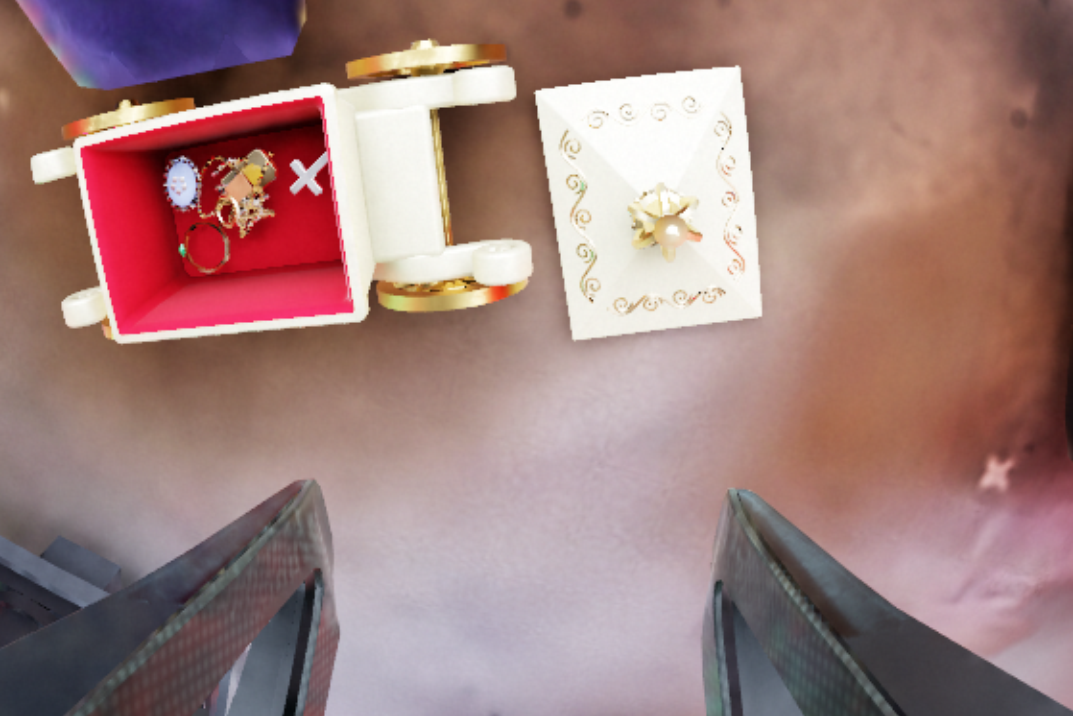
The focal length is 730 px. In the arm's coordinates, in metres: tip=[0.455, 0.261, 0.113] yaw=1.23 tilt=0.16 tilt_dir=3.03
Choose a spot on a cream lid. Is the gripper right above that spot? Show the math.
Cream lid: at (663, 152)
Spot straight below the gripper: (556, 230)
Error right in the image ≈ 0.037 m
Error up in the image ≈ 0.033 m
Image right, in the arm's axes = (cos(yaw), sin(yaw)) = (cos(1.23), sin(1.23)) = (0.334, 0.942)
Image up, in the arm's axes = (-sin(yaw), cos(yaw)) = (-0.942, 0.334)
Move = error right · image right + error up · image up = 0.037 · (0.334, 0.942) + 0.033 · (-0.942, 0.334) = (-0.019, 0.046) m
Target = tip + move = (0.455, 0.261) + (-0.019, 0.046) = (0.436, 0.307) m
Distance to move = √((-0.019)² + 0.046²) = 0.050 m
Lined up (within 0.02 m)? 0.050 ≥ 0.02, so no
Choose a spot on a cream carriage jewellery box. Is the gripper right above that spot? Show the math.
Cream carriage jewellery box: at (350, 225)
Spot straight below the gripper: (556, 230)
Error right in the image ≈ -0.055 m
Error up in the image ≈ 0.019 m
Image right, in the arm's axes = (cos(yaw), sin(yaw)) = (cos(1.23), sin(1.23)) = (0.334, 0.942)
Image up, in the arm's axes = (-sin(yaw), cos(yaw)) = (-0.942, 0.334)
Move = error right · image right + error up · image up = -0.055 · (0.334, 0.942) + 0.019 · (-0.942, 0.334) = (-0.036, -0.045) m
Target = tip + move = (0.455, 0.261) + (-0.036, -0.045) = (0.419, 0.216) m
Distance to move = √((-0.036)² + (-0.045)²) = 0.058 m
Lined up (within 0.02 m)? 0.058 ≥ 0.02, so no
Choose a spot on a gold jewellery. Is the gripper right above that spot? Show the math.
Gold jewellery: at (240, 183)
Spot straight below the gripper: (556, 230)
Error right in the image ≈ -0.099 m
Error up in the image ≈ 0.028 m
Image right, in the arm's axes = (cos(yaw), sin(yaw)) = (cos(1.23), sin(1.23)) = (0.334, 0.942)
Image up, in the arm's axes = (-sin(yaw), cos(yaw)) = (-0.942, 0.334)
Move = error right · image right + error up · image up = -0.099 · (0.334, 0.942) + 0.028 · (-0.942, 0.334) = (-0.059, -0.084) m
Target = tip + move = (0.455, 0.261) + (-0.059, -0.084) = (0.396, 0.177) m
Distance to move = √((-0.059)² + (-0.084)²) = 0.103 m
Lined up (within 0.02 m)? 0.103 ≥ 0.02, so no
